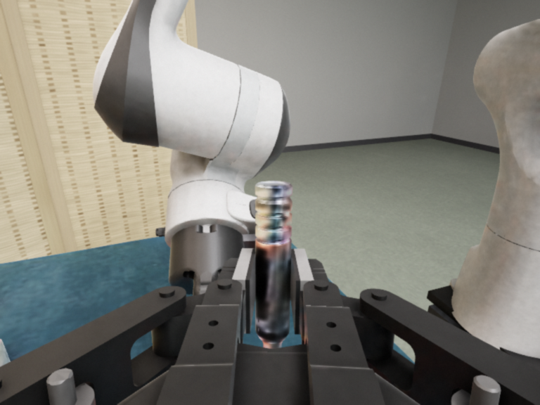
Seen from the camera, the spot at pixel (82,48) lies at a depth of 35.1 inches.
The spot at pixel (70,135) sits 37.1 inches from the camera.
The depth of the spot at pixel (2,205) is 34.5 inches.
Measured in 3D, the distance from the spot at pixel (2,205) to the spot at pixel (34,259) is 15.5 inches.
